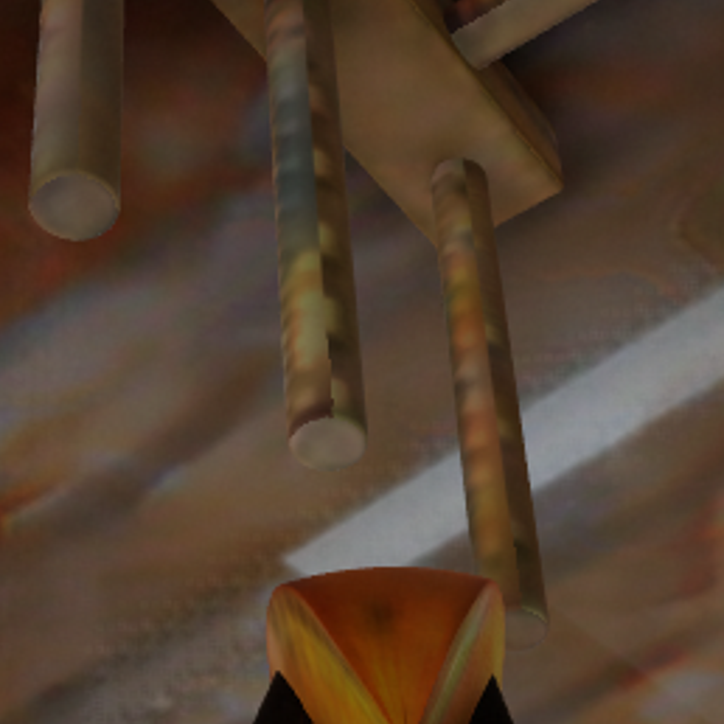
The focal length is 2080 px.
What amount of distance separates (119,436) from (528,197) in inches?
4.01

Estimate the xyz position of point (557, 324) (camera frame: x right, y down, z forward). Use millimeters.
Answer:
(35, -7, 380)

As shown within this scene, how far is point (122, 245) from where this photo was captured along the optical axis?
1.189ft

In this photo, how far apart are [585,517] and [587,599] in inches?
1.04

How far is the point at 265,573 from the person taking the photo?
0.426 meters

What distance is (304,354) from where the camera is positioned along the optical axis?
0.248m

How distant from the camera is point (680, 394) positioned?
0.394 metres

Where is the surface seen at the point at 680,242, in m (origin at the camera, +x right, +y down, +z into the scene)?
(0.056, -0.021, 0.367)

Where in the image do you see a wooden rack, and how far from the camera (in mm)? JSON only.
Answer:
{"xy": [436, 147], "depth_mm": 329}

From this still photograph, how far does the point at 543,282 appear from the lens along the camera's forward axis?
372 mm

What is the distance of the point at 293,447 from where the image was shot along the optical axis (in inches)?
9.56

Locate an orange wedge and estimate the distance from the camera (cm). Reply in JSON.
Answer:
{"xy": [413, 694], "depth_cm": 16.0}

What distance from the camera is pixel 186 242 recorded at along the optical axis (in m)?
0.363

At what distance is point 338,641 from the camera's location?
166mm
